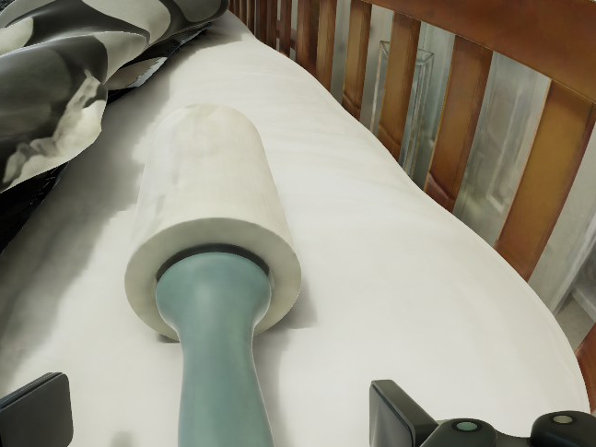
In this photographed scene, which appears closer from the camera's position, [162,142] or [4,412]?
[4,412]

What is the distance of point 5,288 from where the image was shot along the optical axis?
6.58 inches

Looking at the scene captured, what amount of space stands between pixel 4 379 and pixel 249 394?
4.25 inches

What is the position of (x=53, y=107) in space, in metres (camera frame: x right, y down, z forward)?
(-0.118, -0.058, 0.178)

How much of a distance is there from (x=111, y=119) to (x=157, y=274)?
0.229 m

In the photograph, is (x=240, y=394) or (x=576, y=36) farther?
(x=576, y=36)

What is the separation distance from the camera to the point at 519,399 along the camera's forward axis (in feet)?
0.504

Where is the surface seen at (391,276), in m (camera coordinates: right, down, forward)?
(0.043, 0.024, 0.193)

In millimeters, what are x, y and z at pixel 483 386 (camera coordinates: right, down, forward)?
(77, 66, 156)

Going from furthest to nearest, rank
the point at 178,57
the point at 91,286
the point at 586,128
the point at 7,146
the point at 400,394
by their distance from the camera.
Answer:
the point at 178,57, the point at 586,128, the point at 91,286, the point at 7,146, the point at 400,394

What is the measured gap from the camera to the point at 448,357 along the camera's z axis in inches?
6.44

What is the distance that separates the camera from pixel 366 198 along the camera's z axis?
24.5cm

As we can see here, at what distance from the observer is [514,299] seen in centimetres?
19.7

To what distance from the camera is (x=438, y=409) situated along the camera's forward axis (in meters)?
0.148

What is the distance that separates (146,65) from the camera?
15.53 inches

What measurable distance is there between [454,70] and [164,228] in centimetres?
27.1

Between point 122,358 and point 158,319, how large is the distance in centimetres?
2.4

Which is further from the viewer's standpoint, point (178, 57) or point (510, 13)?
point (178, 57)

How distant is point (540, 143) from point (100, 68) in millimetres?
280

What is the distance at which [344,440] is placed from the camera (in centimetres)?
13.8

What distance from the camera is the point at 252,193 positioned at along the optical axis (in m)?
0.146

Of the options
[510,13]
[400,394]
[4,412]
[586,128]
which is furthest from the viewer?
[510,13]

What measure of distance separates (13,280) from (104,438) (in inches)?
3.81
